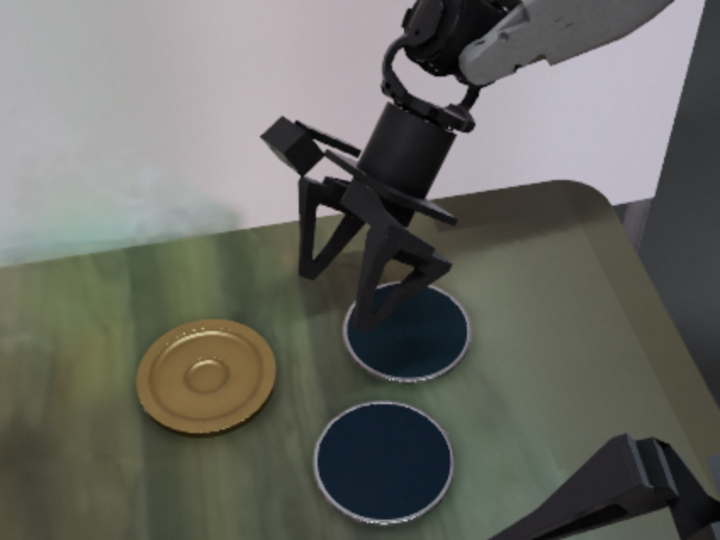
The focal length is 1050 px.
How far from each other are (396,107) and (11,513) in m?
0.41

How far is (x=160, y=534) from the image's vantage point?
2.475ft

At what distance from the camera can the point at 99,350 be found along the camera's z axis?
2.837ft

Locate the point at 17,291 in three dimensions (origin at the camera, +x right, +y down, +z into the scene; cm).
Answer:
(-29.8, 1.8, 90.9)

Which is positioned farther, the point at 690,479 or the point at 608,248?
the point at 608,248

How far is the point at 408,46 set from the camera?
0.74 meters

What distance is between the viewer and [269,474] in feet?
2.58

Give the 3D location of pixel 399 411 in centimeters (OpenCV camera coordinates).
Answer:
(3.1, 10.9, 81.4)

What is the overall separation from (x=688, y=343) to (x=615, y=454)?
1.49m

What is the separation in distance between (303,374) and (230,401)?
63mm

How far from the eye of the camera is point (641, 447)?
0.39 m

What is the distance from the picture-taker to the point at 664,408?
2.684 feet

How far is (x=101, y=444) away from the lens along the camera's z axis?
80.5 cm

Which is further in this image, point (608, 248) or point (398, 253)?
point (608, 248)

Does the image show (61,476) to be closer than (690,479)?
No

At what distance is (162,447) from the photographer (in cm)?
80.2

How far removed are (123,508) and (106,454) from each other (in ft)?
0.16
